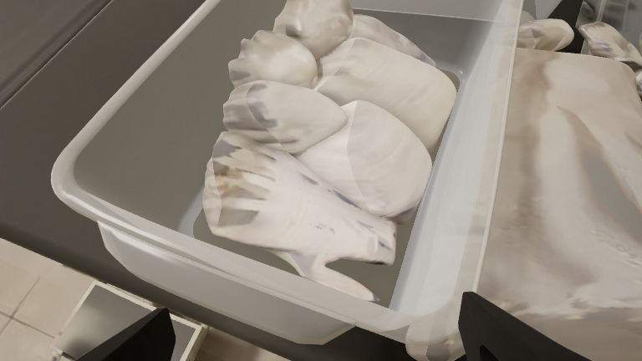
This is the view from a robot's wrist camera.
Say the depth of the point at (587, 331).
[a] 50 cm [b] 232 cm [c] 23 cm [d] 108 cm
c
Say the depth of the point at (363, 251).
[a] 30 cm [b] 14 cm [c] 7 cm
a
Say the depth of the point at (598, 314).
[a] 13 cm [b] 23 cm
b
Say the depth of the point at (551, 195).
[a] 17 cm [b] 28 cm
b
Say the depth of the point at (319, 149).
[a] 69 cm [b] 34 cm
b
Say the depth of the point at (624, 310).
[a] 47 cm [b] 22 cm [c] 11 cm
b
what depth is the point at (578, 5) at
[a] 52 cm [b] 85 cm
a
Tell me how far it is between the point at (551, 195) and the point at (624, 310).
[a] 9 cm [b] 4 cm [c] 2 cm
a
